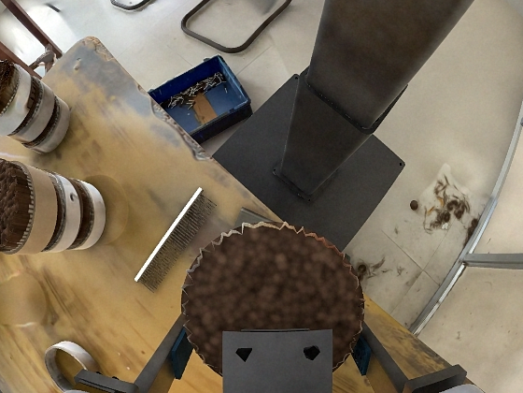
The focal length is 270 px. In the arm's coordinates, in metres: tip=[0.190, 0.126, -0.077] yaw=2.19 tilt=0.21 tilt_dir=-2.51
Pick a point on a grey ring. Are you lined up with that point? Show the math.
Grey ring: at (50, 356)
Going straight down, the gripper lands at: (269, 316)
Gap right in the picture: about -0.335 m
Gap up in the picture: about -0.158 m
Picture right, in the arm's axes = (cos(yaw), sin(yaw)) = (cos(2.19), sin(2.19)) = (-0.580, 0.814)
Picture up, in the arm's axes = (-sin(yaw), cos(yaw)) = (-0.814, -0.580)
Move = gap right * picture right + gap up * picture up = -0.335 * (-0.580, 0.814) + (-0.158) * (-0.814, -0.580) = (0.323, -0.181) m
Target = tip + move = (0.190, 0.126) + (0.323, -0.181) = (0.513, -0.055) m
Length of the move = sqrt(0.323^2 + (-0.181)^2) = 0.370 m
Lined up (within 0.02 m)? 0.370 >= 0.02, so no
